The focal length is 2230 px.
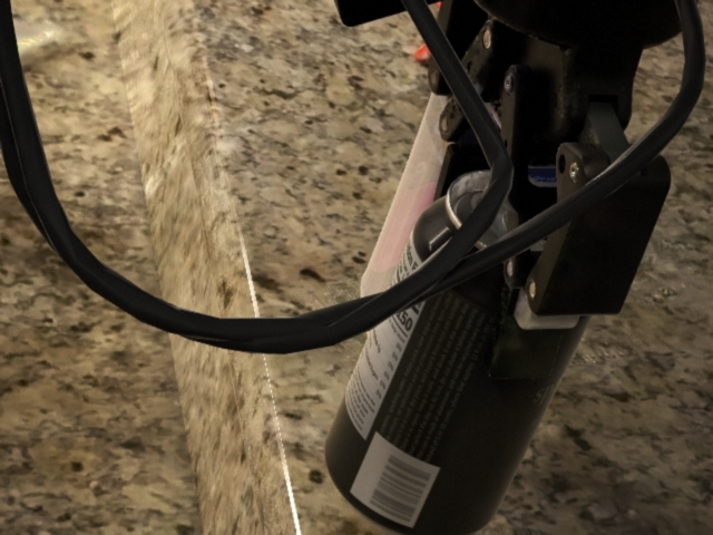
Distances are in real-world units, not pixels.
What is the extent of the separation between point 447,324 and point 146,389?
1.237 feet

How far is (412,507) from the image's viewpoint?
2.479 ft

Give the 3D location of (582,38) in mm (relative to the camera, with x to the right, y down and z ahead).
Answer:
(65, -66, 642)

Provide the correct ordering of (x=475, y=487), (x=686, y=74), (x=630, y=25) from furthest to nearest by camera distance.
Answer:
(x=475, y=487) > (x=630, y=25) > (x=686, y=74)

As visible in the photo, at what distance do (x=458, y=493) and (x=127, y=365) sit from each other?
359 mm

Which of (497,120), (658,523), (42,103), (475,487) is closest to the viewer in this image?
(497,120)

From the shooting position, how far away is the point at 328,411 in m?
0.909

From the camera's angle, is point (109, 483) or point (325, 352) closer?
point (325, 352)

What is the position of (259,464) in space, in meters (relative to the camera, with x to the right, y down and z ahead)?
(-0.039, 0.079, 0.901)

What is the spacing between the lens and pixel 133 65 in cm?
126.2

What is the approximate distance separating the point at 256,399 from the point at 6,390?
6.89 inches

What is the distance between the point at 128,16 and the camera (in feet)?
4.232

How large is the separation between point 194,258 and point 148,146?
0.141 metres

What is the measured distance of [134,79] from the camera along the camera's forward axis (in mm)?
1255

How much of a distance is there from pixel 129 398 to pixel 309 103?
169mm

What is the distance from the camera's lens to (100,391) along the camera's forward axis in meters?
1.059

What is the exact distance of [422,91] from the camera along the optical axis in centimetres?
113.3

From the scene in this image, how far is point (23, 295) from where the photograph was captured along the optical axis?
1.099 m

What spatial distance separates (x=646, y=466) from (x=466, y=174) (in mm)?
248

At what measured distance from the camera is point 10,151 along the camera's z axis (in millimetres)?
481

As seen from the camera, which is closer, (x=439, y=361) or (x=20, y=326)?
(x=439, y=361)

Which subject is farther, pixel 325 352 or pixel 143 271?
pixel 143 271

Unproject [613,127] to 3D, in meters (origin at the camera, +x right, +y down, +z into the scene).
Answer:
(0.075, -0.041, 0.650)
